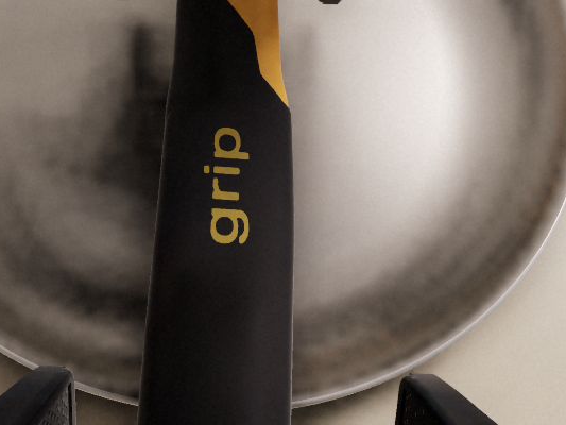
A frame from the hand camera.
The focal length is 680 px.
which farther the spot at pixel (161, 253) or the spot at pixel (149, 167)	The spot at pixel (149, 167).
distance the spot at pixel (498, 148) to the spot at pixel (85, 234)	11.7 centimeters.
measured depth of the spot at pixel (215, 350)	13.3 centimeters.
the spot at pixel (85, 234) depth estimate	17.5 centimeters.
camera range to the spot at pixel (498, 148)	19.5 centimeters.
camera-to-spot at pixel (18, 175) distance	17.9 centimeters.
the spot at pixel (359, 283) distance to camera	17.8 centimeters.
